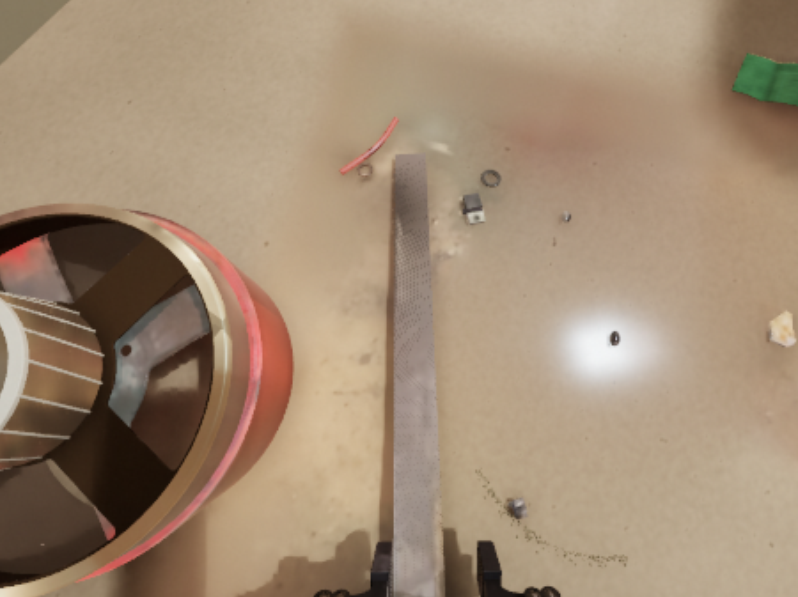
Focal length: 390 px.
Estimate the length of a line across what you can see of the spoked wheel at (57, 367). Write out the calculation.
True size: about 13.6 cm
Edges: (57, 203), (57, 589)
Apparent size = 589 - 203 = 386 px
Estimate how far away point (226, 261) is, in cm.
17.0
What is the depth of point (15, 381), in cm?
10.7
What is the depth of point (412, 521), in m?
0.19
